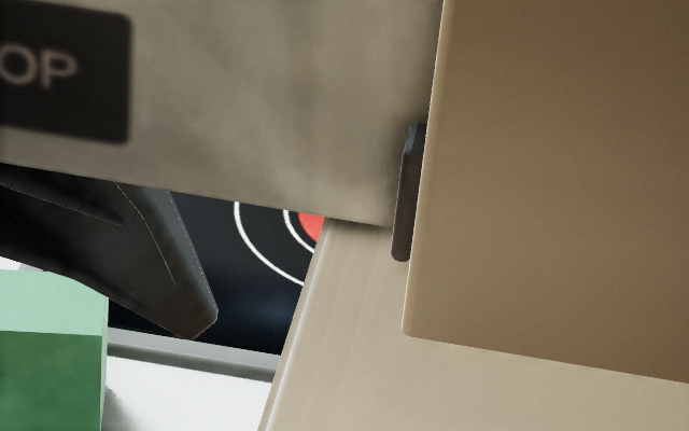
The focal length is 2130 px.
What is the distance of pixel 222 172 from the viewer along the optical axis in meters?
0.191

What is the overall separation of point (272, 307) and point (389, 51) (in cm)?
43.6

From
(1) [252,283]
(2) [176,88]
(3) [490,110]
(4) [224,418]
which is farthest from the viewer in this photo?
(1) [252,283]

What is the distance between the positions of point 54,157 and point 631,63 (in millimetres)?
58

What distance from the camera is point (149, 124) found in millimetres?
190

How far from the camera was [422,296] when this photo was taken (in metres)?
0.178

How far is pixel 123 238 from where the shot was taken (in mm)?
422

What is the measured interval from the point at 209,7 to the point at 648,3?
0.041 meters

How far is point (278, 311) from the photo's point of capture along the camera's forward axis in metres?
0.613

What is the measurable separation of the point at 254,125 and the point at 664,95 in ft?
0.133

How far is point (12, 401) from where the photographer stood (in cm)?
55.5

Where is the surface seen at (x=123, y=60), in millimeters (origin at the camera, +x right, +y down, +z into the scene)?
(-19, -14, 186)

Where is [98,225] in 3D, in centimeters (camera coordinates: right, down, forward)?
(-4.9, 0.2, 42.2)

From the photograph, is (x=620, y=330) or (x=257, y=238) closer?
(x=620, y=330)

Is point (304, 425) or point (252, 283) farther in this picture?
point (252, 283)

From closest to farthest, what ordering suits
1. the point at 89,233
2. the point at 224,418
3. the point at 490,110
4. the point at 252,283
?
the point at 490,110
the point at 89,233
the point at 224,418
the point at 252,283

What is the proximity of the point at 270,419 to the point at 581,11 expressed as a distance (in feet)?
0.133

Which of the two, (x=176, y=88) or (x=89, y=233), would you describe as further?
(x=89, y=233)

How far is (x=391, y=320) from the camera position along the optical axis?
182 mm

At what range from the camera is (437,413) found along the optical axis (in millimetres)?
172

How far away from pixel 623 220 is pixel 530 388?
17 millimetres

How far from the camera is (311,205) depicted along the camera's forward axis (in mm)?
191

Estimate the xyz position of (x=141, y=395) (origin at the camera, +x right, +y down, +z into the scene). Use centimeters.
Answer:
(-5.6, 4.9, 58.3)
